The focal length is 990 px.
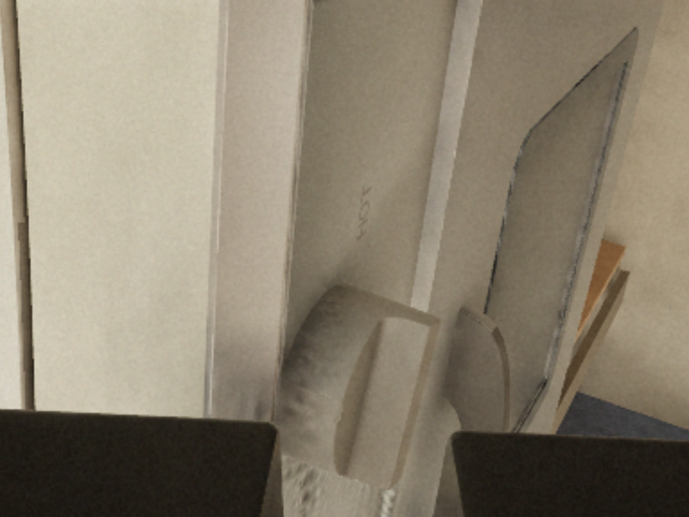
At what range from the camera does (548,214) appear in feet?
1.32

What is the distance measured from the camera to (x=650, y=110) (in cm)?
78.4

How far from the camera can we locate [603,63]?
394 mm

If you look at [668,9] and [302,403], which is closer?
[302,403]

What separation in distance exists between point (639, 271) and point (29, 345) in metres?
0.79

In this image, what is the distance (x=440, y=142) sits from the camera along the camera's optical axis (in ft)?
0.81

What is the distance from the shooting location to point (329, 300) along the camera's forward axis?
205 mm

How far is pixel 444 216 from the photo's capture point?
253 millimetres

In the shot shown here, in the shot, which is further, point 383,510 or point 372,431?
point 383,510

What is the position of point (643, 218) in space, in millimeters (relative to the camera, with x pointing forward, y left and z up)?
(820, -246, 33)

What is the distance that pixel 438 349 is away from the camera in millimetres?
292

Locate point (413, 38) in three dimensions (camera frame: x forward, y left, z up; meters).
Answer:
(0.211, -0.015, 0.047)

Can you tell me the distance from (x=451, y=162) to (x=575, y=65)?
4.85 inches

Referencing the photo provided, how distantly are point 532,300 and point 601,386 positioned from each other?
1.648 ft

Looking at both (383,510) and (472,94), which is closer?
(472,94)

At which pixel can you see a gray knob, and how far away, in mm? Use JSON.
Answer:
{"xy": [361, 345], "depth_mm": 196}

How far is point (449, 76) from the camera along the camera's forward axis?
0.24 m
